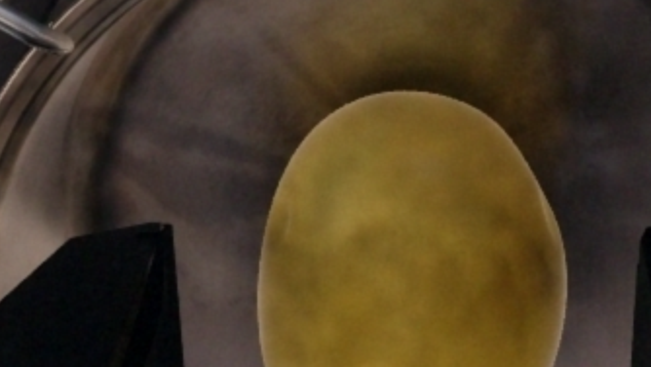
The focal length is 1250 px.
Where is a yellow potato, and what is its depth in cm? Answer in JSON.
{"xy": [466, 291], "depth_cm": 12.0}
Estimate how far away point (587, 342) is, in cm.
16.2
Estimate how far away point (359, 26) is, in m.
0.148
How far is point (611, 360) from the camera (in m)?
0.163
